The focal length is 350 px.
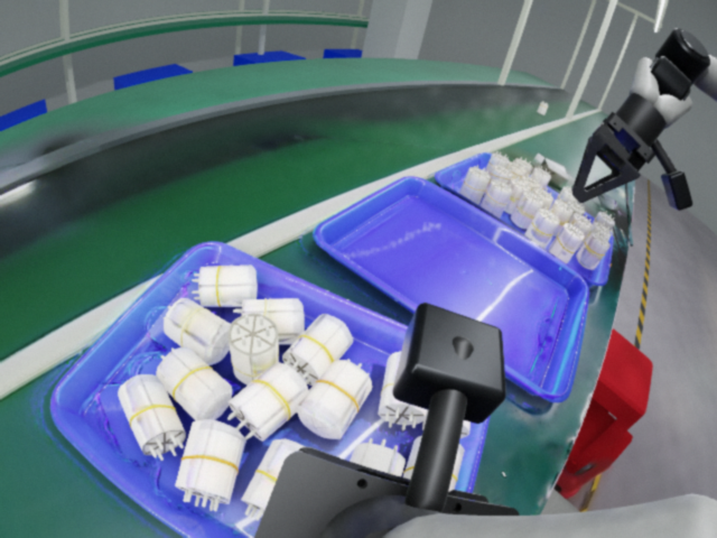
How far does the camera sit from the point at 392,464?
22.4 centimetres

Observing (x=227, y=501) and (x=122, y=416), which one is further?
(x=122, y=416)

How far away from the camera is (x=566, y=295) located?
45.9cm

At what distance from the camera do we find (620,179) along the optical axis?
29.4cm

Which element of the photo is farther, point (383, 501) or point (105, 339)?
point (105, 339)

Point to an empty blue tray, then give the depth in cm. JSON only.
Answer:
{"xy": [410, 216], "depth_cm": 51.5}

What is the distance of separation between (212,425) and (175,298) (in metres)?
0.16

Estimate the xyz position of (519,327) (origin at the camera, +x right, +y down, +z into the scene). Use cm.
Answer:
(19.3, 7.1, 39.2)

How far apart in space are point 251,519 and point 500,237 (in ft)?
1.57

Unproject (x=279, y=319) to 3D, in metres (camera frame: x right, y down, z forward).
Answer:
(-0.068, 0.044, 0.297)

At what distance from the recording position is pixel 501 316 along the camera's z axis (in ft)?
1.31

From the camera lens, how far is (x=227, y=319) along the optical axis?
32.8cm

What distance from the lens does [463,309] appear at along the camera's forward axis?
0.40 metres

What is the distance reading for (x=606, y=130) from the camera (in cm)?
28.4

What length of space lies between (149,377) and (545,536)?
275mm

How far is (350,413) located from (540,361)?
0.795 feet

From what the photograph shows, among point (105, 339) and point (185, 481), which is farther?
point (105, 339)

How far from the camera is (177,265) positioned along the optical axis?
32.9 centimetres
